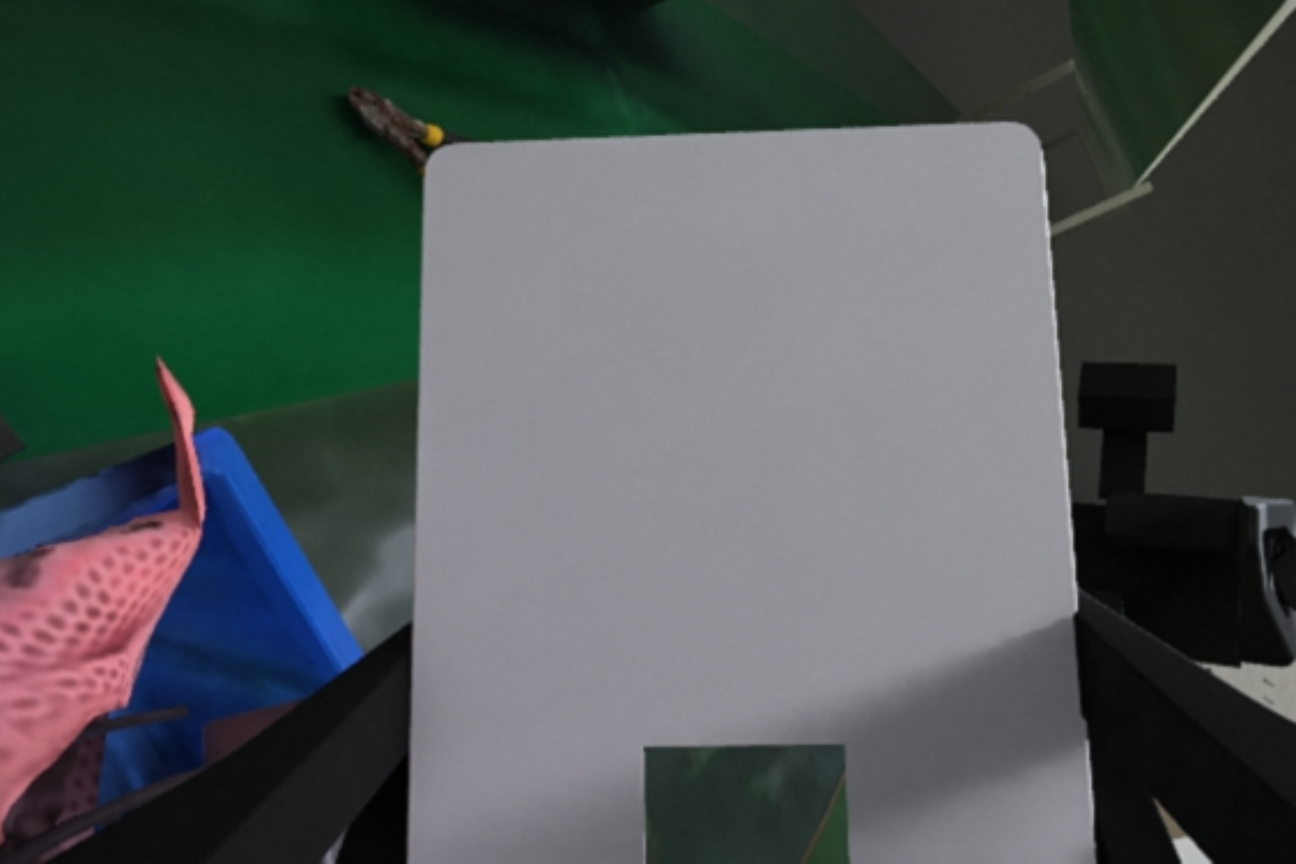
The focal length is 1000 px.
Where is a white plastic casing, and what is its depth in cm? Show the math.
Position in the image: (692, 437)
Edge pixels: (416, 492), (1068, 492)
Apparent size = 1068 - 416 = 652 px
Actual size ≈ 6.7 cm
Depth = focal length · actual size / apparent size = 1000 · 6.7 / 652 = 10.3 cm
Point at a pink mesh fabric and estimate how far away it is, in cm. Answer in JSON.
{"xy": [35, 612], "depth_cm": 18.3}
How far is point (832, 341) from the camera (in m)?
0.104
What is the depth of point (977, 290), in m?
0.105
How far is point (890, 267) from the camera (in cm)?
10.5
